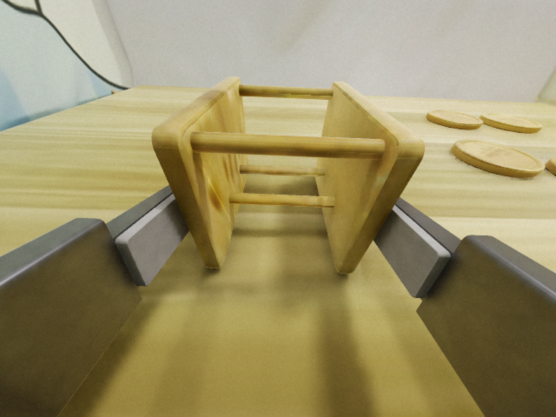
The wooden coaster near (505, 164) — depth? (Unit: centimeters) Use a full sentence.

The distance between the lens and the wooden coaster near (505, 164) is 18.3 centimetres.

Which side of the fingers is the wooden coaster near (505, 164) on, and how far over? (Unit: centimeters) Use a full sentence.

To line the gripper up with the wooden coaster near (505, 164), it needs to move 22.0 centimetres right.

